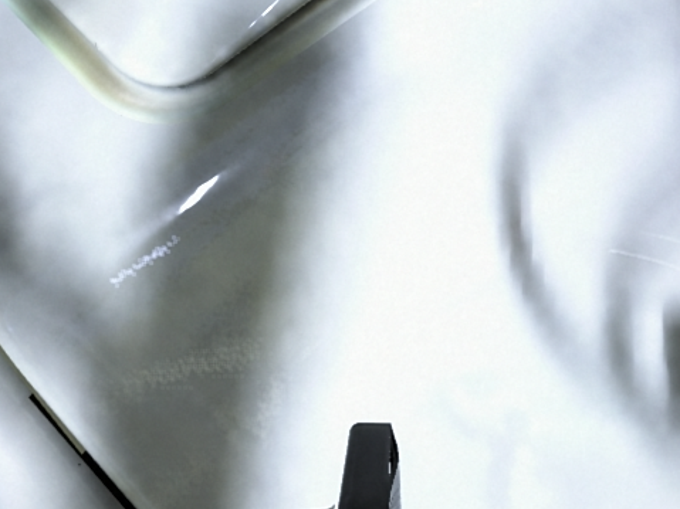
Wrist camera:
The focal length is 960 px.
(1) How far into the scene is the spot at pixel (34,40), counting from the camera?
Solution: 33.9 cm
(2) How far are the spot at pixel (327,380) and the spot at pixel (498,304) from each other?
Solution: 6.3 cm
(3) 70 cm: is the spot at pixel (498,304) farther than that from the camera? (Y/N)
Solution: N
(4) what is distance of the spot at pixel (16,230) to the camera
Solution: 33.1 cm
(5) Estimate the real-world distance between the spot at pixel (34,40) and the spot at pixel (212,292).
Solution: 10.8 cm
